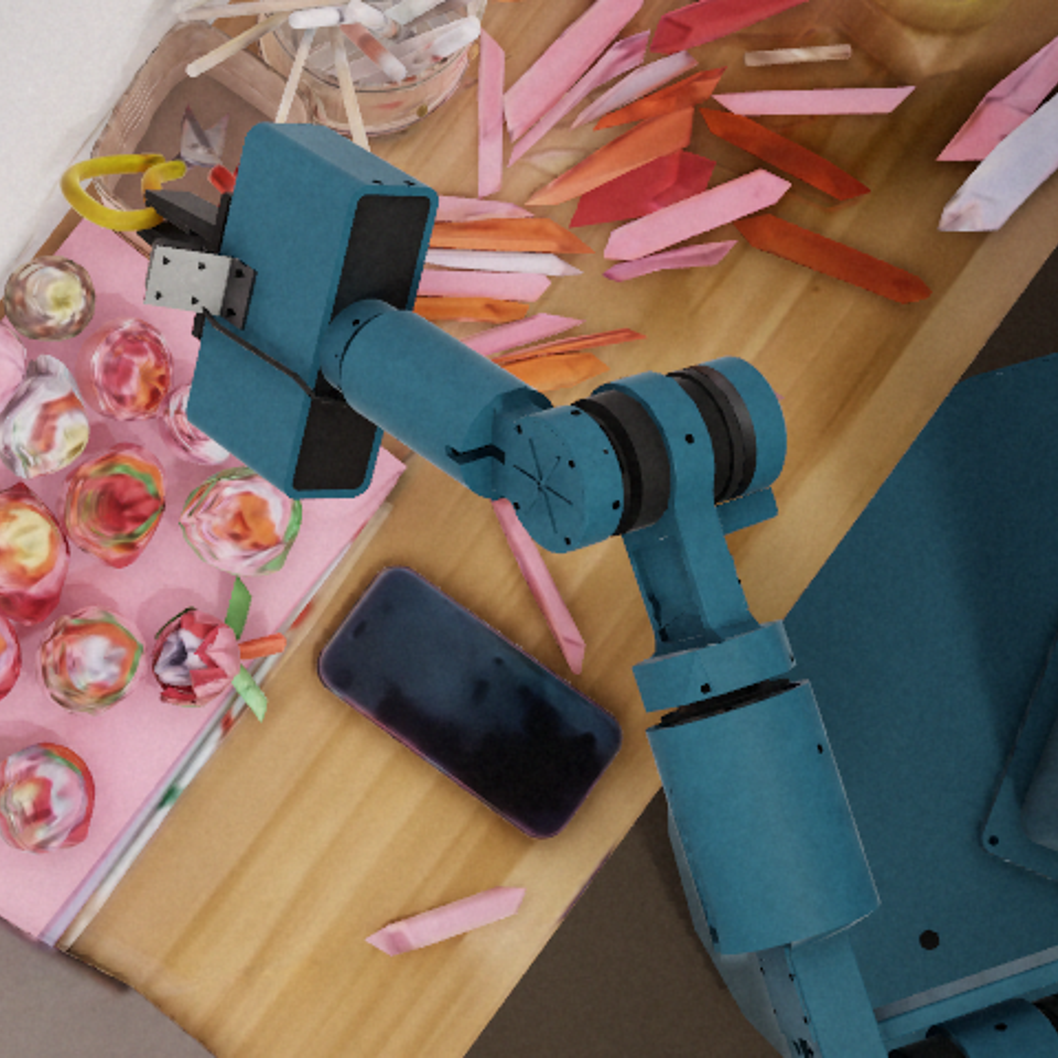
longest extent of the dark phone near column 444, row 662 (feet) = 0.5
